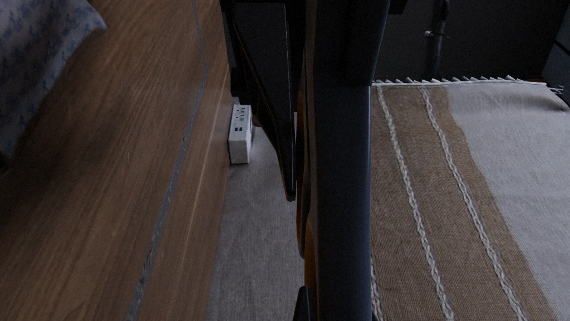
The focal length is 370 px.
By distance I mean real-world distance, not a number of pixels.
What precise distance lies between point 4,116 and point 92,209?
0.325 ft

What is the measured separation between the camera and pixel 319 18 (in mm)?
64

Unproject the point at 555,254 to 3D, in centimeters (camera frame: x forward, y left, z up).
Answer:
(64.9, -47.2, -16.5)

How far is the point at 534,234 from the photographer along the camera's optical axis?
0.680 m

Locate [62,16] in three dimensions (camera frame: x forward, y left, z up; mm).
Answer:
(226, 135, 87)

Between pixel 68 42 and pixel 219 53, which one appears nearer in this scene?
pixel 68 42

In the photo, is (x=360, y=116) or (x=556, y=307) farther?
(x=556, y=307)

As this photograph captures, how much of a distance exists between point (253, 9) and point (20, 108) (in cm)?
13.5

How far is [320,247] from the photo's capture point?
0.241 ft

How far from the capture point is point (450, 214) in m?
0.715

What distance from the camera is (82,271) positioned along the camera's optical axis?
0.249 metres

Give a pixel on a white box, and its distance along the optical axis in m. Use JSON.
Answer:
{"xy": [242, 146], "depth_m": 0.821}

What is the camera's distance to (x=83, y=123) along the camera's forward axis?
9.97 inches

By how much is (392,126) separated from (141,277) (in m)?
0.706

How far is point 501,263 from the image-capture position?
0.640 meters

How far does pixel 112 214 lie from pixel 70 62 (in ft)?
0.392

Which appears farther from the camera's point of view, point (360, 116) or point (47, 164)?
point (47, 164)

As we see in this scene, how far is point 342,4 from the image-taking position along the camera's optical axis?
0.203ft
